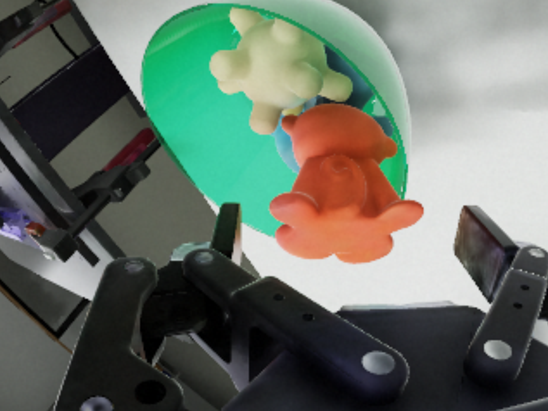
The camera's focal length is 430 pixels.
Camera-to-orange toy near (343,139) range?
The camera is separated from the orange toy near (343,139) by 199 millimeters.
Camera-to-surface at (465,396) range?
Along the camera's viewing axis, the surface at (465,396) is 71 millimeters out.
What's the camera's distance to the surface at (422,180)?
Measured from the camera, the surface at (422,180) is 285 millimeters away.
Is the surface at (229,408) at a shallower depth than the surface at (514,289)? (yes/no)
yes
